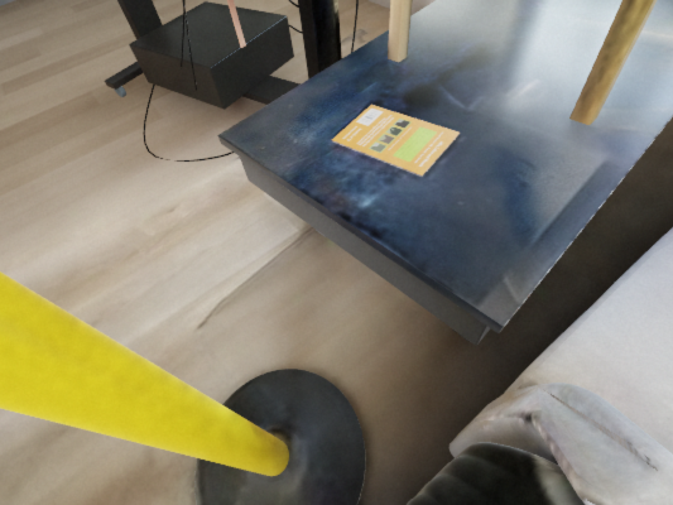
Find the distance between the picture book located at column 397, row 129 and the barrier post located at column 100, row 386. -> 63 centimetres
Estimate depth: the barrier post located at column 100, row 386. -> 24 centimetres
Depth-wise, how much farther is point column 288, row 323 than the picture book located at column 397, row 129? -> 23 centimetres
what is distance of point column 509, row 330 to the camera -> 87 centimetres
Work out how far point column 292, row 373 is from the camera's viewpoint. -> 83 centimetres
